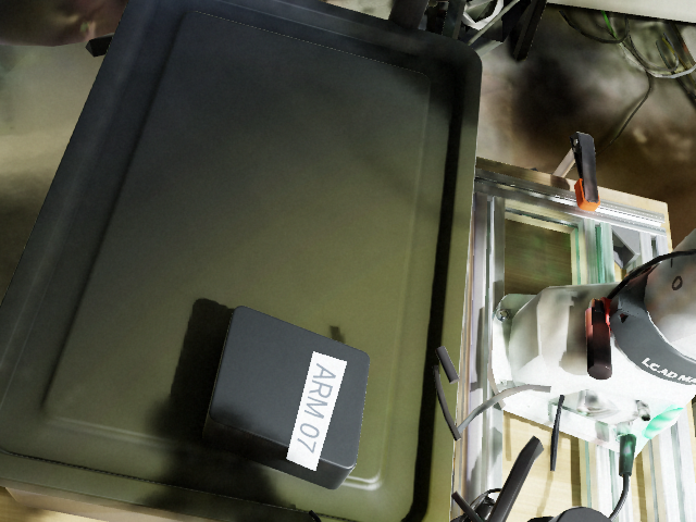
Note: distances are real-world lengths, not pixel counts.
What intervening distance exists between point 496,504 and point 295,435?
0.783 ft

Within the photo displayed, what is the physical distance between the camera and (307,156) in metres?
0.875

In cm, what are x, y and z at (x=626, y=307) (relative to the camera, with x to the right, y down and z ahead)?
(25.9, 4.3, 82.0)

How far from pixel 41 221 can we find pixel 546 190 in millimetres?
601

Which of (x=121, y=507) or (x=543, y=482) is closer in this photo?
(x=121, y=507)

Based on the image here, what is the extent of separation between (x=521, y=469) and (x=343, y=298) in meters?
0.228

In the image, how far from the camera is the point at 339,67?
37.39 inches

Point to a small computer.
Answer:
(308, 396)

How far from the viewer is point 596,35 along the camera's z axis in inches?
101.13

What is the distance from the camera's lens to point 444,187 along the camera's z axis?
35.63 inches

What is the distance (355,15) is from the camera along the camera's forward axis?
0.981 meters

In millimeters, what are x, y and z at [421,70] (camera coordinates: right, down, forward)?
(82, -214, 989)

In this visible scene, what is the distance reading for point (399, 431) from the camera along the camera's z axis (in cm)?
75.1

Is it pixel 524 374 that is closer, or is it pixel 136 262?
pixel 136 262

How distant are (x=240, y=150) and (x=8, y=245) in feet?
3.568

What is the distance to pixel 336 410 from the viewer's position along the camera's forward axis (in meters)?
0.682

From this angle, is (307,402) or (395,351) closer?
(307,402)

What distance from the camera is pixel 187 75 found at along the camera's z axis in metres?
0.892
